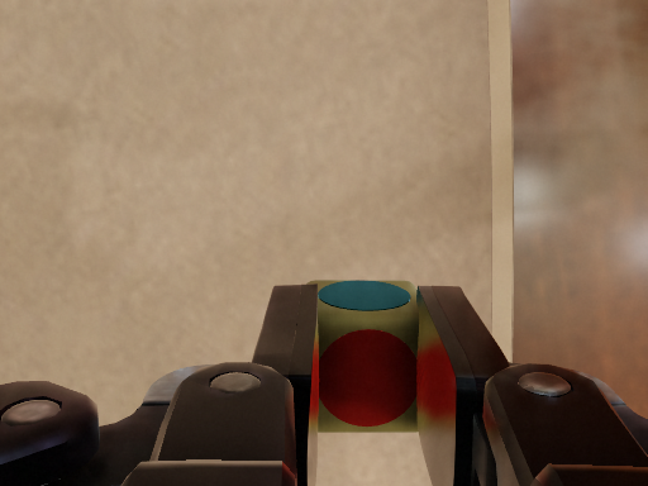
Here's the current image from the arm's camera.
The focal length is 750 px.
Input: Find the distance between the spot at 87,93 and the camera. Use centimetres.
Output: 23.9 cm
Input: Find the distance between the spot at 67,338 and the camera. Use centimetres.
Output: 25.8 cm
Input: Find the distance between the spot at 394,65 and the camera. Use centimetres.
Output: 23.3 cm
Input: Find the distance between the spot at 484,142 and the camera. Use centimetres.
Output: 23.7 cm
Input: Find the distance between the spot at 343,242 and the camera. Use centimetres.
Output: 24.6 cm
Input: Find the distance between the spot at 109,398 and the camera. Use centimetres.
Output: 26.2 cm
